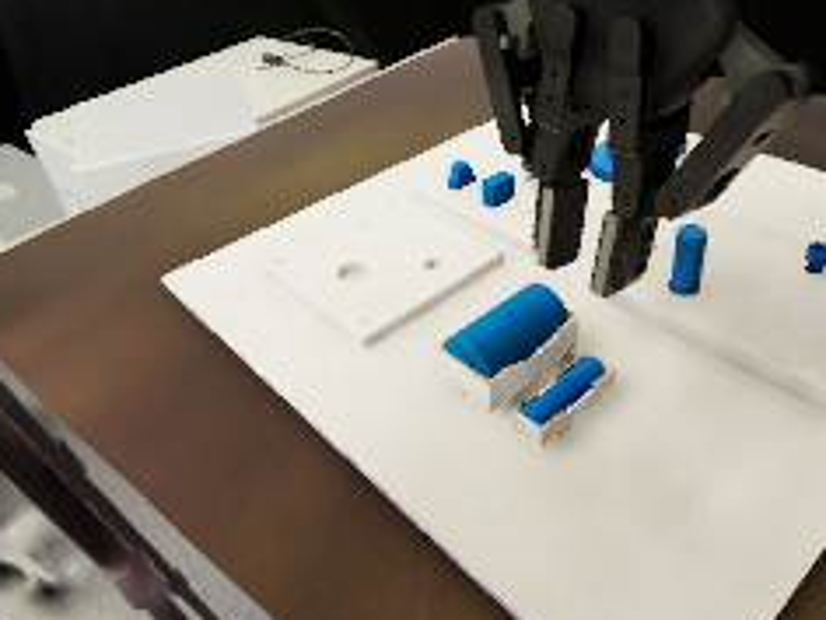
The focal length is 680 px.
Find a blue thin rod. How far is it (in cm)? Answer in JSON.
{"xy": [579, 383], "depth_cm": 31.8}
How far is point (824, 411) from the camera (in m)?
0.309
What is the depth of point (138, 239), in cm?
49.4
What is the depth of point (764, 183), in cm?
47.3
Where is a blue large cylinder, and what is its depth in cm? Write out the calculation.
Pixel: (505, 341)
Opposite edges: (463, 364), (559, 299)
Apparent span = sqrt((559 - 463)**2 + (364 - 299)**2) = 116 px
Actual span ~ 6.0 cm
Distance = focal length * actual span / apparent span = 680 * 6.0 / 116 = 35.2 cm
